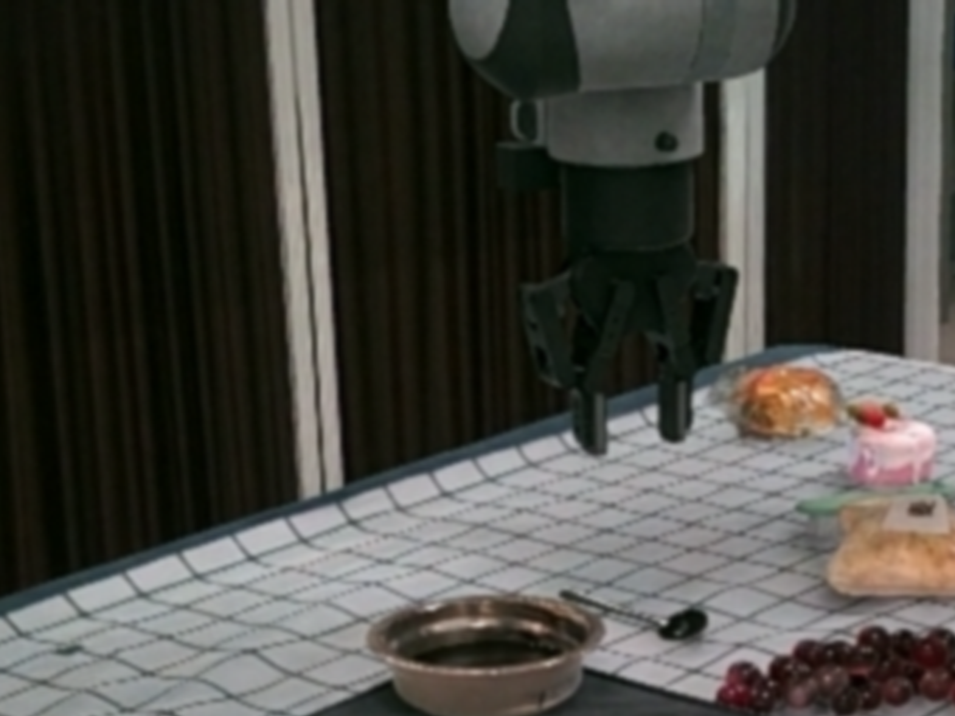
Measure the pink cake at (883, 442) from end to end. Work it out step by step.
Actual span ≈ 6.6 cm
Opposite edges: (845, 442), (934, 442)
Span in pixels = 934 − 845 = 89 px
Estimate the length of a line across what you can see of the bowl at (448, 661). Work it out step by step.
Actual span ≈ 11.1 cm
Opposite edges: (382, 658), (584, 658)
Span in pixels = 584 − 382 = 202 px
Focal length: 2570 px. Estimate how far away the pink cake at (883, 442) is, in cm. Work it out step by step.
Depth = focal length × actual span / span in pixels = 2570 × 6.6 / 89 = 190.6 cm
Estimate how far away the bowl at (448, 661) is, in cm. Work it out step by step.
Depth = focal length × actual span / span in pixels = 2570 × 11.1 / 202 = 141.2 cm
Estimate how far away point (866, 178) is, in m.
2.858
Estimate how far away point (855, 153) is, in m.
2.807
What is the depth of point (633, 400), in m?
2.150
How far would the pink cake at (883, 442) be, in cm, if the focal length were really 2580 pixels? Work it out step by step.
Depth = focal length × actual span / span in pixels = 2580 × 6.6 / 89 = 191.3 cm
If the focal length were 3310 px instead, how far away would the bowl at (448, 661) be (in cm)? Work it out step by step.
Depth = focal length × actual span / span in pixels = 3310 × 11.1 / 202 = 181.9 cm
